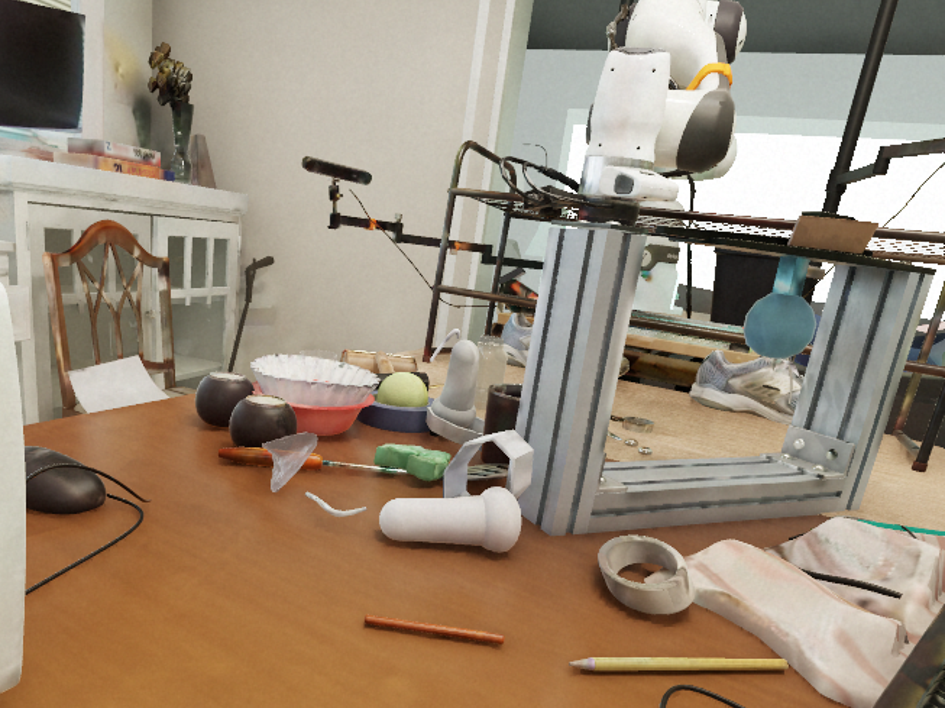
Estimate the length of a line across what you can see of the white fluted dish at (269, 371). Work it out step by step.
Physical span ≈ 13.8 cm
Edge pixels: (253, 372), (373, 389)
Span in pixels = √((373 - 253)² + (389 - 372)²) = 121 px
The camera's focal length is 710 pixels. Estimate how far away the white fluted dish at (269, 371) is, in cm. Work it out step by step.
Distance = focal length · physical span / span in pixels = 710 · 13.8 / 121 = 81.0 cm
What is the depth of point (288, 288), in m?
2.798
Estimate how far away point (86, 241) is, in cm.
193.7
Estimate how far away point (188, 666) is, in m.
0.389
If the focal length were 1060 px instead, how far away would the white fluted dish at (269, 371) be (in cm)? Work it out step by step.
Distance = focal length · physical span / span in pixels = 1060 · 13.8 / 121 = 120.9 cm
